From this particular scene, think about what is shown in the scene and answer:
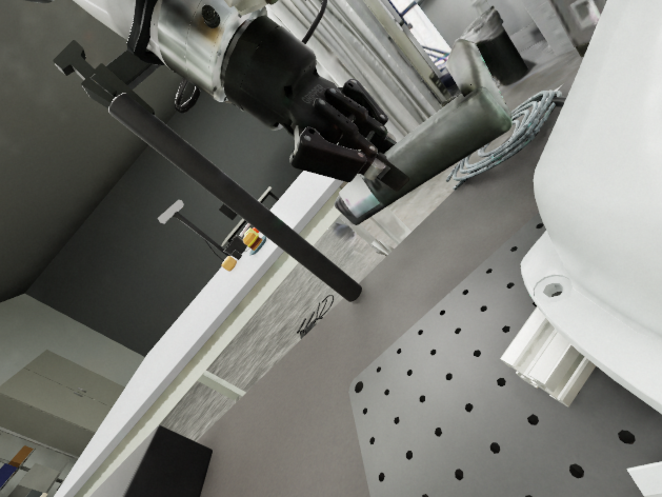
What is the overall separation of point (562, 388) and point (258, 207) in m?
0.30

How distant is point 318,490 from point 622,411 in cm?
22.1

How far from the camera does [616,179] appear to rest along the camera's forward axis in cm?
8.7

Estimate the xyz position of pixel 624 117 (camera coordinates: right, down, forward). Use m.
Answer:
(0.087, -0.039, 0.086)

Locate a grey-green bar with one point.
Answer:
[459, 139]

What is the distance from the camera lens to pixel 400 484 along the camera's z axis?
0.18 metres

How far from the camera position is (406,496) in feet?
0.57

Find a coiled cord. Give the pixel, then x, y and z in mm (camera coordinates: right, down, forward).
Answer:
(503, 151), at (186, -105, 313)

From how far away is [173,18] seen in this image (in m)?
0.21

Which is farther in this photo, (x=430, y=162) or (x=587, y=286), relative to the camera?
(x=430, y=162)

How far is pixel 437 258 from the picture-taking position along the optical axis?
12.59 inches

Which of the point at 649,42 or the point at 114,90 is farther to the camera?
the point at 114,90

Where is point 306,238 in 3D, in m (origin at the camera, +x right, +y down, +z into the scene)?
(-0.069, -0.030, 0.844)

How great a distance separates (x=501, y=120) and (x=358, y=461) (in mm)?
277

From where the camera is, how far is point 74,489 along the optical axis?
0.85 metres

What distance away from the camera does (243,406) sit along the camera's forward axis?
446mm

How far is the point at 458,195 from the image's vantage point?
1.214 feet

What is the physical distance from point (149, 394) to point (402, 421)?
90.6 centimetres
